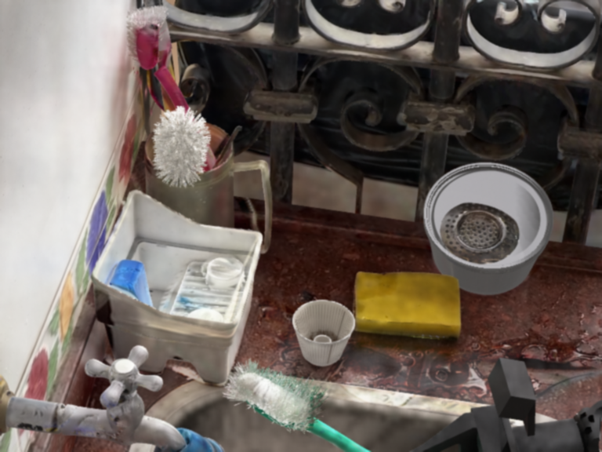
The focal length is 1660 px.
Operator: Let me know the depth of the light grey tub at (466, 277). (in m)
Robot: About 1.70 meters
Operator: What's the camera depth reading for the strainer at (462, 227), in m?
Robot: About 1.70 meters
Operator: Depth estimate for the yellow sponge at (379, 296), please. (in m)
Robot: About 1.69 meters
